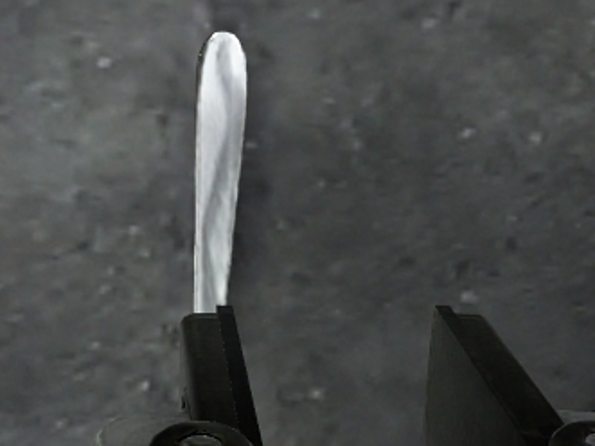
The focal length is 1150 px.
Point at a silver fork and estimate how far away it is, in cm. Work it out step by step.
Location: (227, 107)
Edge pixels: (196, 171), (240, 172)
Size in the image = √((240 - 196)² + (172 - 171)²) = 44 px
Real size ≈ 1.1 cm
Depth = focal length × real size / size in the image = 1150 × 1.1 / 44 = 28.8 cm
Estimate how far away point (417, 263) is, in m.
0.295
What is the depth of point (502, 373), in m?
0.146
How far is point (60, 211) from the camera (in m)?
0.285
